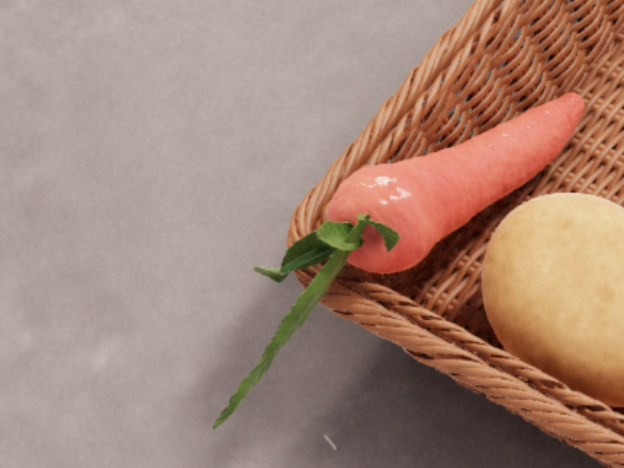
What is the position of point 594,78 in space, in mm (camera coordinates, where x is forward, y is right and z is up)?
(1253, 115, 63)

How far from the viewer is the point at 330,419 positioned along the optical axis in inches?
46.80

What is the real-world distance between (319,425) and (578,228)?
0.132 m

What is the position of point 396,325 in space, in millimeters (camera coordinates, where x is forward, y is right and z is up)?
(1134, 31, -34)

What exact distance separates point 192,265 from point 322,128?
8.3 centimetres

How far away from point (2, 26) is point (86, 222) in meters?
0.111

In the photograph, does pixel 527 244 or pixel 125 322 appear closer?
pixel 527 244

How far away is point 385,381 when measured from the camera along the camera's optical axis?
119.6 centimetres

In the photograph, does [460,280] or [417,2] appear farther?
[417,2]

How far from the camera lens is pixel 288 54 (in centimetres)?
128.9

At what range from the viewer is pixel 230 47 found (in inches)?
50.97

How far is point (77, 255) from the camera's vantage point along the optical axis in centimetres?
124.3

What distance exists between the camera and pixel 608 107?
1.242 meters

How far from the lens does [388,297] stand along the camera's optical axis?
1140 mm

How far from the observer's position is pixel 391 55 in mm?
1284

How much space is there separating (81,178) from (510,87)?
181 mm

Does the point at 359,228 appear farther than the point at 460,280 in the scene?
No

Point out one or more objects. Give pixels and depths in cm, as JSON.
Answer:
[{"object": "yellowish-brown oval produce", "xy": [581, 329], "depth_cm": 112.1}, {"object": "red carrot", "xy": [449, 189], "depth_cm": 115.8}]
